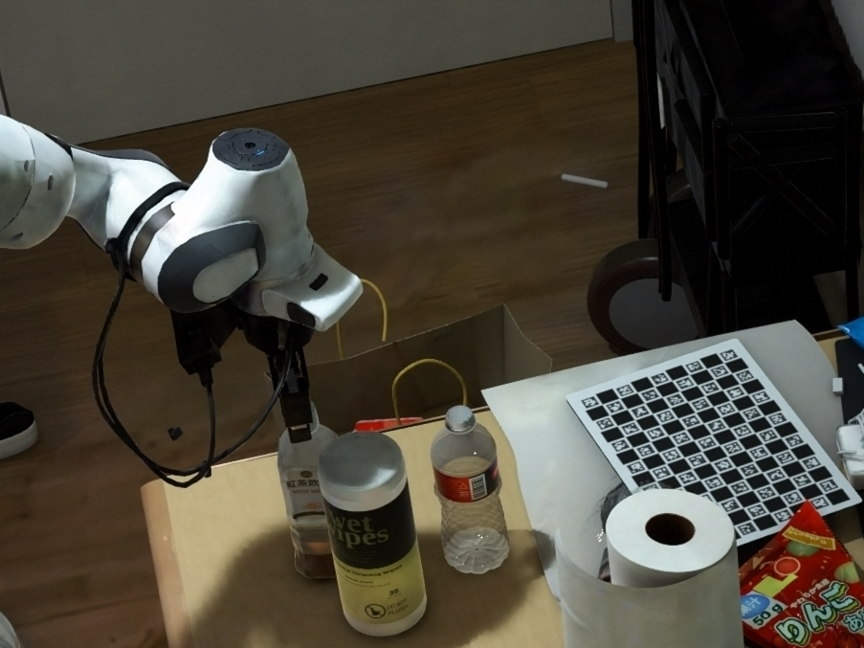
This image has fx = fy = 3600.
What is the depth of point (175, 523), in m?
3.739
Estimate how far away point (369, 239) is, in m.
5.177
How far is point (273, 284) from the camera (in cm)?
334.7
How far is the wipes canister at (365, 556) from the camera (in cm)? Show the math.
True span ≈ 8.5 cm
Opposite edges: (334, 562), (419, 548)
Apparent span = √((419 - 334)² + (562 - 548)²) = 86 px
Distance = focal length × true span / apparent span = 3600 × 8.5 / 86 = 355.8 cm
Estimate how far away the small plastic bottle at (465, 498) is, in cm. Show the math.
True span ≈ 5.9 cm
Opposite edges: (440, 502), (499, 493)
Apparent span = √((499 - 440)² + (502 - 493)²) = 60 px
Distance = focal length × true span / apparent span = 3600 × 5.9 / 60 = 354.0 cm
